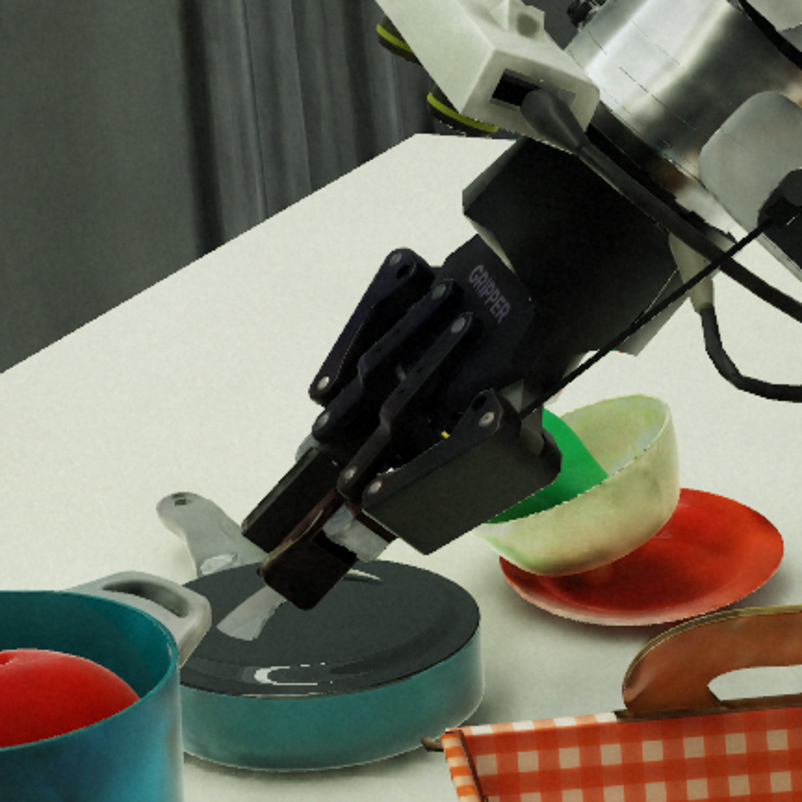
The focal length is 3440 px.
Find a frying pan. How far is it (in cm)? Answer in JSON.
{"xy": [457, 680], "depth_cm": 108.2}
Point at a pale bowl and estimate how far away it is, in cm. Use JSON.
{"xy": [643, 470], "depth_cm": 115.1}
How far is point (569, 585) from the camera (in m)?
1.19
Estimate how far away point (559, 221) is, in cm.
102.8
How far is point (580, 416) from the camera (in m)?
1.22
